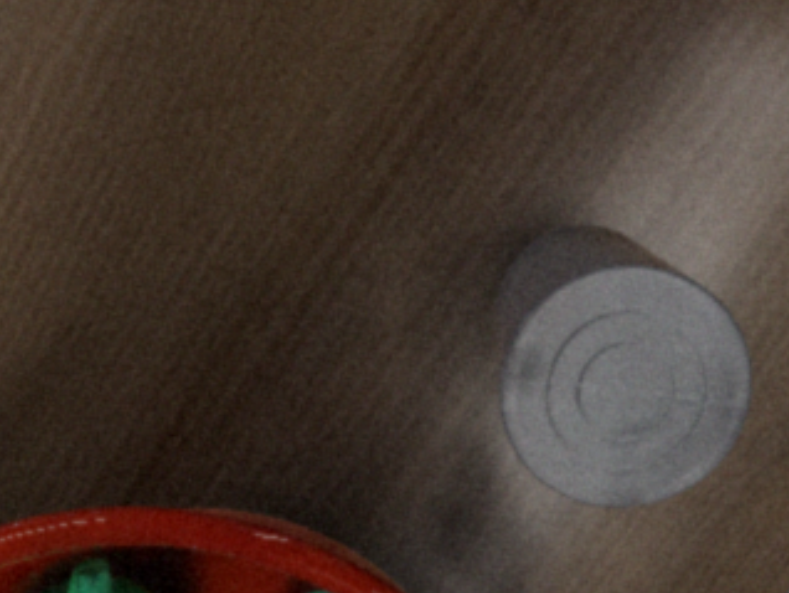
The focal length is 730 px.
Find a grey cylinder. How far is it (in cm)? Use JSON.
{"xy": [628, 348], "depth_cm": 12.1}
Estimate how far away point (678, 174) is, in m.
0.175
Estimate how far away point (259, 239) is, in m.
0.178
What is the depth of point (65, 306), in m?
0.181
